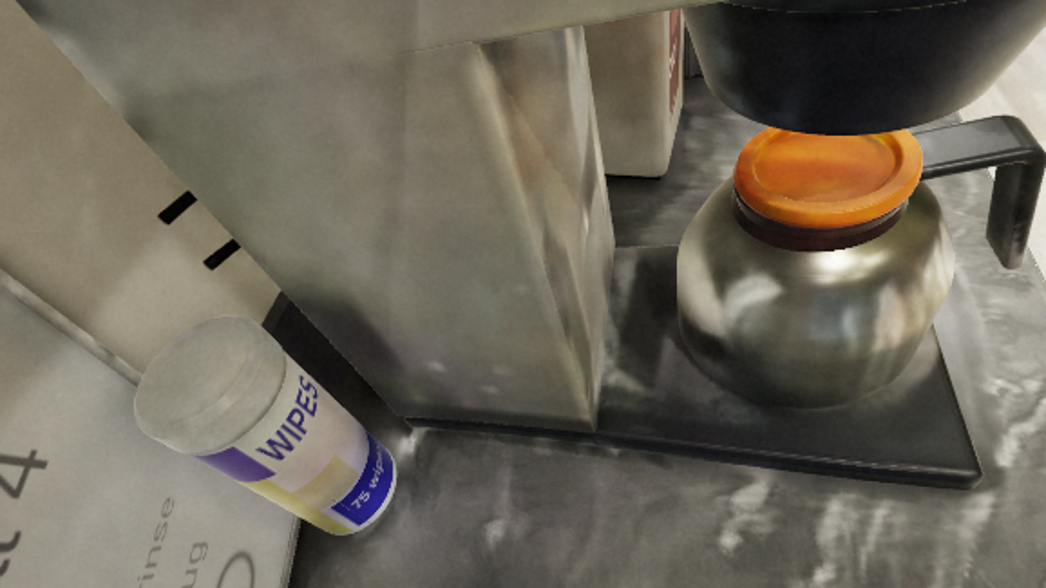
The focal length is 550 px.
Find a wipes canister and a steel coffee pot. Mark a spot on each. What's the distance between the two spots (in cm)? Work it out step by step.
Wipes canister: pixel (294, 460), depth ≈ 35.1 cm
Steel coffee pot: pixel (809, 286), depth ≈ 32.2 cm
Offset in the image plane ≈ 33.0 cm
Depth offset = 35.1 - 32.2 = 2.9 cm
Total distance = √(offset in the image plane² + depth offset²) = √(33.0² + 2.9²) = 33.1 cm
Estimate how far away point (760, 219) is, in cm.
32.8
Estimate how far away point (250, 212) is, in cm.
28.3
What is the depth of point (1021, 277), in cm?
44.1
